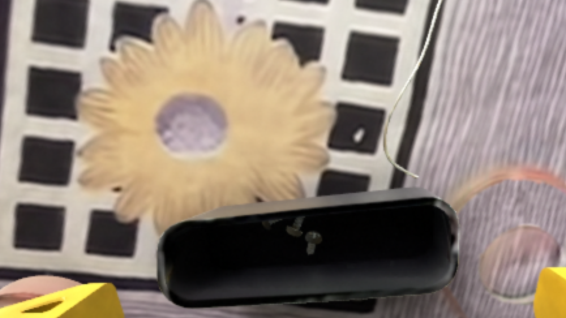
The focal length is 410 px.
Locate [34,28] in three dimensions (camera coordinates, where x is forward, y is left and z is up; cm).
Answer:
(12.4, 7.0, 3.8)

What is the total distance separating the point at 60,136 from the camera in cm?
13.0

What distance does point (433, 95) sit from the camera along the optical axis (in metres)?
0.117

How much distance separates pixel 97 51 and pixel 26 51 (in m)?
0.020

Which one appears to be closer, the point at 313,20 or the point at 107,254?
the point at 313,20

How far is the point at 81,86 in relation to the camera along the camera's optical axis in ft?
0.413

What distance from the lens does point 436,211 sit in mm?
116

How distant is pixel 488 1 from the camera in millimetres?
110

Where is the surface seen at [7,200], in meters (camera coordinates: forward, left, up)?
(0.135, 0.082, -0.012)

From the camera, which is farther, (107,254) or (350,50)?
(107,254)

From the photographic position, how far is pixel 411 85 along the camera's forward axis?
0.117 metres

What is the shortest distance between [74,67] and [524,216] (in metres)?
0.143

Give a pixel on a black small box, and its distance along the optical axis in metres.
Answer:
(378,228), 0.124 metres

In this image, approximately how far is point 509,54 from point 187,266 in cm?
10.9

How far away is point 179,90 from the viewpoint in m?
0.123

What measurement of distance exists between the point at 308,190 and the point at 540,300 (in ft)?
0.218

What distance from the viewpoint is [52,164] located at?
13.2cm
